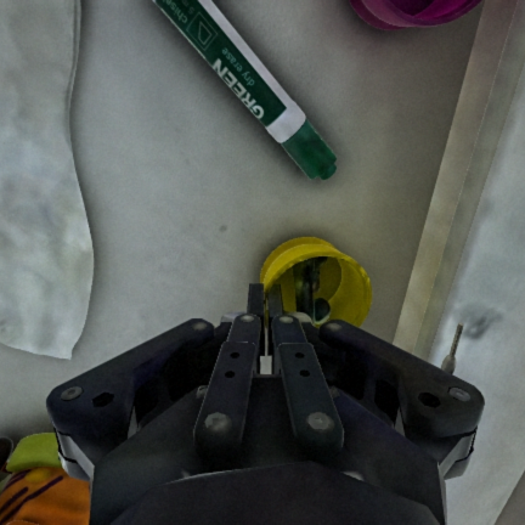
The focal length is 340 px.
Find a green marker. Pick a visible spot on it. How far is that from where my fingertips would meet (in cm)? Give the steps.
Where the fingertips would meet: at (266, 298), depth ≈ 18.4 cm
Green marker: at (270, 105), depth ≈ 15.0 cm
Ahead = object depth - fingertip depth = 15.0 - 18.4 = -3.4 cm
Right of the fingertips ≈ 0.2 cm
Down from the fingertips ≈ -8.9 cm
Distance = √(ahead² + right² + down²) = √((-3.4)² + 0.2² + (-8.9)²) = 9.5 cm
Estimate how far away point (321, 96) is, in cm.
16.9
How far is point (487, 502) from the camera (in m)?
0.21
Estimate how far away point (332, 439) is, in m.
0.08
